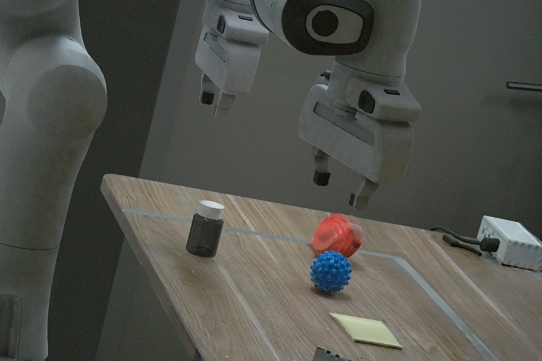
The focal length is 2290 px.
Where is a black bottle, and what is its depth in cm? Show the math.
Location: (203, 247)
Opposite edges: (199, 256), (208, 218)
Size in the image = √((208 - 199)² + (256 - 218)²) = 39 px
Real size ≈ 6.0 cm
Distance from the camera = focal length · real size / size in the image = 2290 · 6.0 / 39 = 352.3 cm
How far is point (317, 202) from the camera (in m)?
5.12
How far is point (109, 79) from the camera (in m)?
4.91
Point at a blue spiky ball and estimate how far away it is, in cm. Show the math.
Location: (328, 264)
Opposite edges: (327, 292), (333, 251)
Size in the image = √((333 - 327)² + (292 - 251)²) = 41 px
Real size ≈ 6.2 cm
Distance from the camera = focal length · real size / size in the image = 2290 · 6.2 / 41 = 346.3 cm
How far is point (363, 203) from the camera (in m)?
2.79
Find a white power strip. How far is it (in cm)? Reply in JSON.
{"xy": [519, 253], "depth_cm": 380.3}
